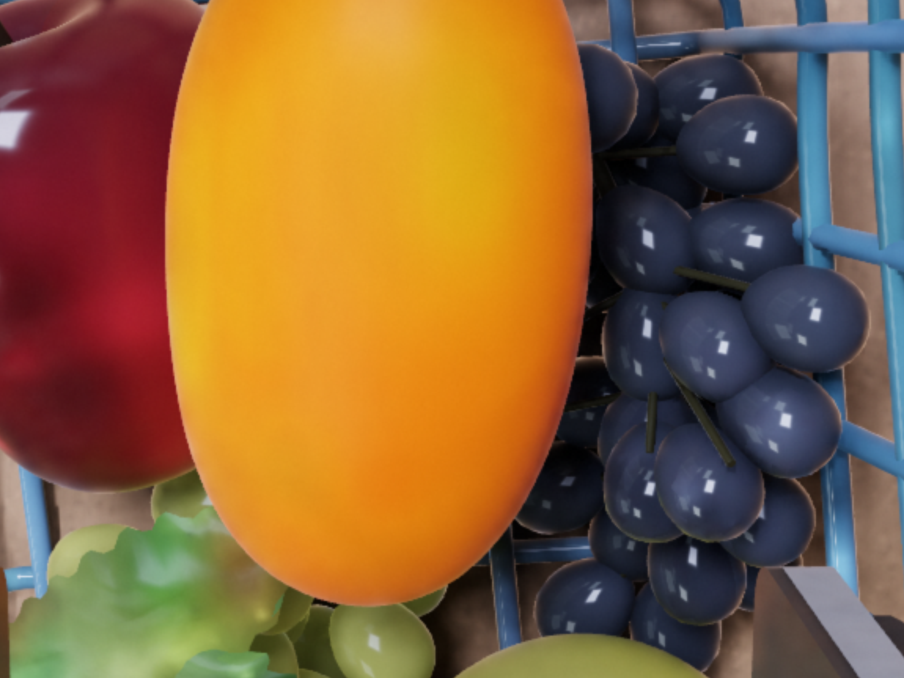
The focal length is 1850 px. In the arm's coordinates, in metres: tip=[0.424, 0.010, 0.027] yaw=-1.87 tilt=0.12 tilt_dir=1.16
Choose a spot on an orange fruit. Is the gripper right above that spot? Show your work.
Orange fruit: at (378, 96)
Going straight down, the gripper lands at: (422, 479)
Offset right in the picture ≈ -0.005 m
Offset up in the picture ≈ 0.052 m
Picture right, in the arm's axes = (cos(yaw), sin(yaw)) = (cos(-1.87), sin(-1.87)) = (-0.295, -0.956)
Picture up, in the arm's axes = (-sin(yaw), cos(yaw)) = (0.956, -0.295)
Move = offset right × picture right + offset up × picture up = -0.005 × (-0.295, -0.956) + 0.052 × (0.956, -0.295) = (0.051, -0.011) m
Goal = tip + move = (0.424, 0.010) + (0.051, -0.011) = (0.475, -0.001) m
Length of the move = √(0.051² + (-0.011)²) = 0.052 m
Lined up (within 0.02 m)? 0.052 ≥ 0.02, so no
